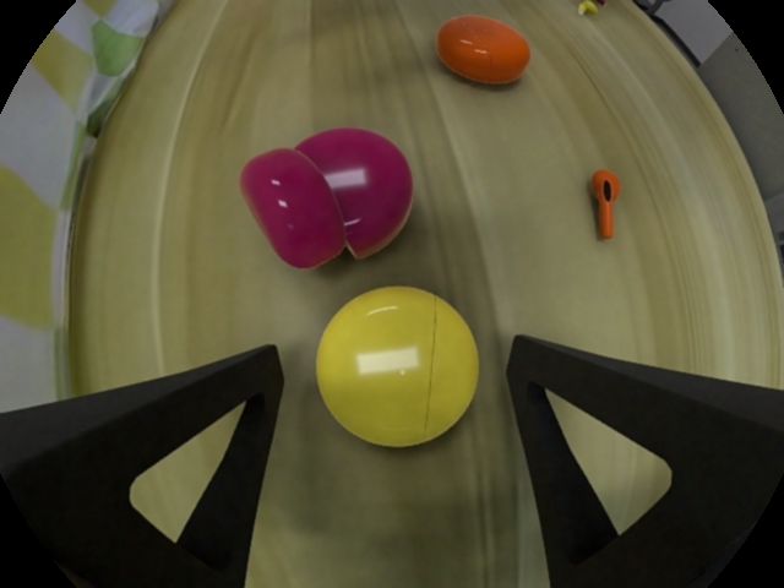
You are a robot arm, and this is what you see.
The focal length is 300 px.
* **dist the orange earbud seen at (600,185) to the yellow charging case seen at (418,392) (m):** 0.112
* **width of the yellow charging case seen at (418,392) in scene (m):** 0.046
